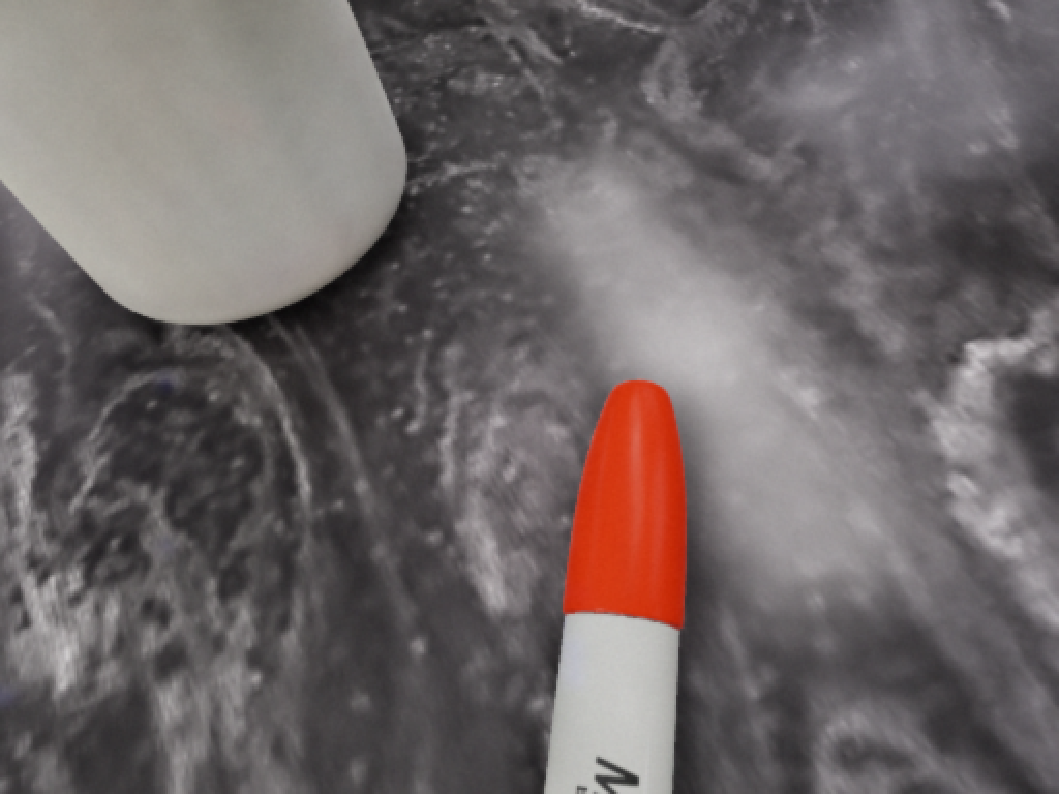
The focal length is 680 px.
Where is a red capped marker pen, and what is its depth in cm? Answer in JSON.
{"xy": [613, 708], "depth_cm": 11.2}
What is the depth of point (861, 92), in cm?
20.6
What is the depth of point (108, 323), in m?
0.198
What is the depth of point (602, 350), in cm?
16.9
